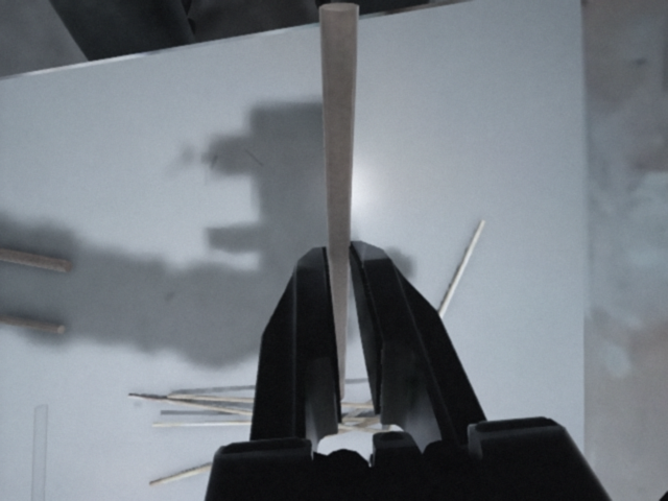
**Question:** Is the tool tip left of the long wooden stick seen at [198, 471]? Write 1 for yes and 0 for no.
**Answer:** 0

**Question:** Tell me the distance from the viewpoint to the long wooden stick seen at [198, 471]. Report lengths in mm. Reply in plain English.
**Answer:** Looking through the camera, the long wooden stick seen at [198, 471] is about 225 millimeters away.

